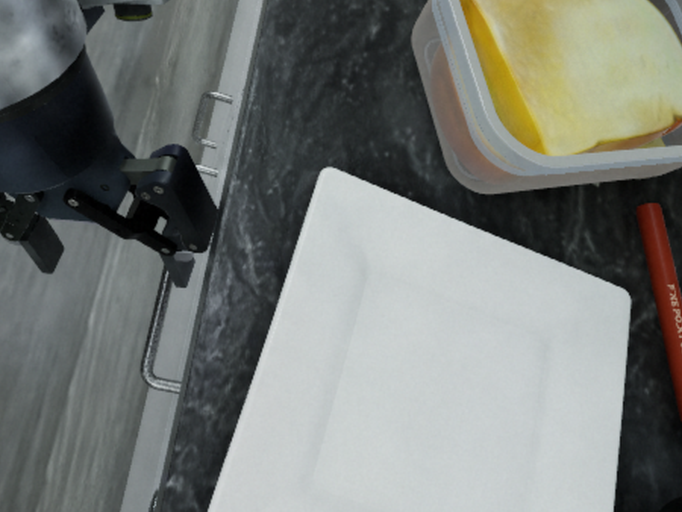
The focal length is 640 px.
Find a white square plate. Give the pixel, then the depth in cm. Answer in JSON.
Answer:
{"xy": [464, 480], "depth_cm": 29.8}

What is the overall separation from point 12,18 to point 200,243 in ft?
0.492

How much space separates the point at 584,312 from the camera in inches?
13.41

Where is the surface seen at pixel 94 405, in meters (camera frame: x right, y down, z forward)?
(-0.412, 0.249, 1.050)

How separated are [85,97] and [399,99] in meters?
0.170

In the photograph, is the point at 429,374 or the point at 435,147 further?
the point at 435,147

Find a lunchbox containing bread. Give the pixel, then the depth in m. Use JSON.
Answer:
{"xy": [440, 24], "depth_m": 0.327}

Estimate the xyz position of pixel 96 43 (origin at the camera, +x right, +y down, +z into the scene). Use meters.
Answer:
(-0.491, -0.427, 1.233)

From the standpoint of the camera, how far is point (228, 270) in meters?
0.298

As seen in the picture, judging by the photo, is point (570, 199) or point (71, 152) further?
point (570, 199)

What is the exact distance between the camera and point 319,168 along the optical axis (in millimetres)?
330

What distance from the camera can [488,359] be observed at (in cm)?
32.1

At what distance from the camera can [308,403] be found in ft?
0.914

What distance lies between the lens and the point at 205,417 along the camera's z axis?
276mm

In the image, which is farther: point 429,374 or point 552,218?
point 552,218

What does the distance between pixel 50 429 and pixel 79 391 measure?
72 millimetres

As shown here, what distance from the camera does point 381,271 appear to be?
314 millimetres

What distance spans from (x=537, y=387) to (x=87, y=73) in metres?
0.263

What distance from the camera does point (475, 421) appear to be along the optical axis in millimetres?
309
